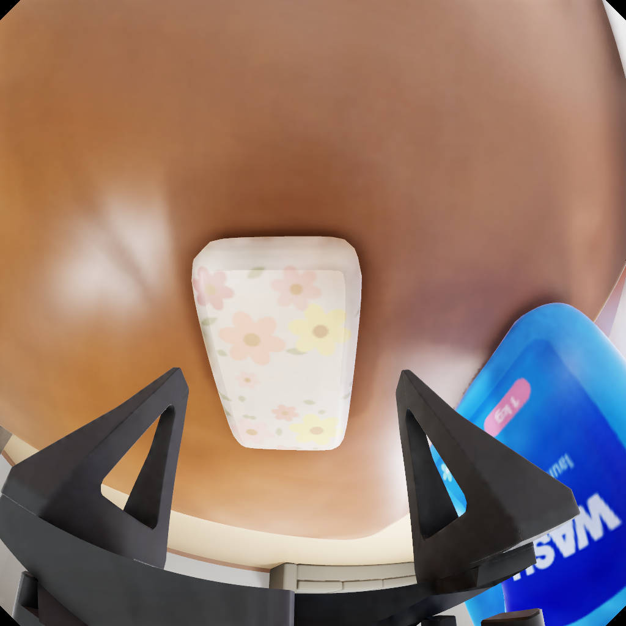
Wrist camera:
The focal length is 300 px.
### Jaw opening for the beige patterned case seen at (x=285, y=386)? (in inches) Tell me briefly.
Close to 2.2 inches.

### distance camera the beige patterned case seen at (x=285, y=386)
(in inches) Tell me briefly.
Roughly 4.5 inches from the viewpoint.

